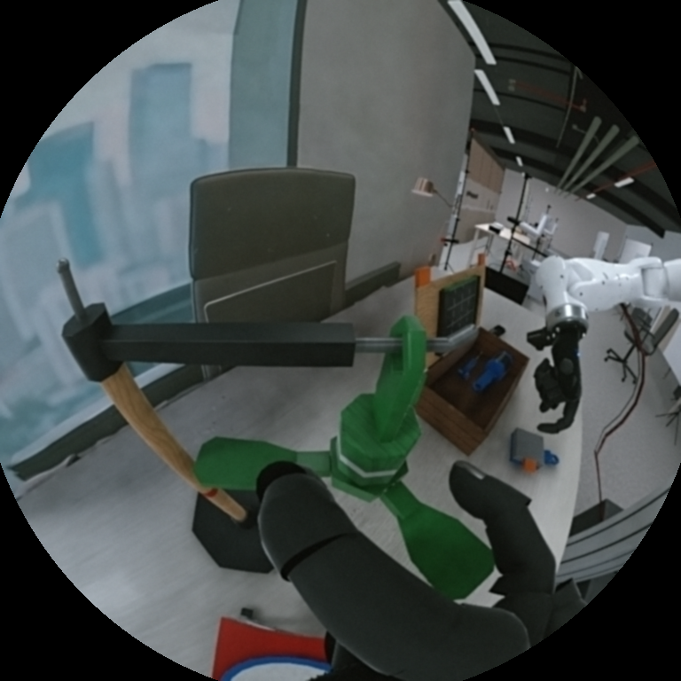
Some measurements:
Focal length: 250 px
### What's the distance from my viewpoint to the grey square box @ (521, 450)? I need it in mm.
approx. 321 mm

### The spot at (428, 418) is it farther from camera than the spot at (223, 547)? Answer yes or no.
yes

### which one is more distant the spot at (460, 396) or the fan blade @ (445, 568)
the spot at (460, 396)

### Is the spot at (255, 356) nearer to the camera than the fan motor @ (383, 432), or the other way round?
the spot at (255, 356)

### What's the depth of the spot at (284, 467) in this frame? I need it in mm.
approx. 82 mm

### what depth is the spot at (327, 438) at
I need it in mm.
approx. 368 mm

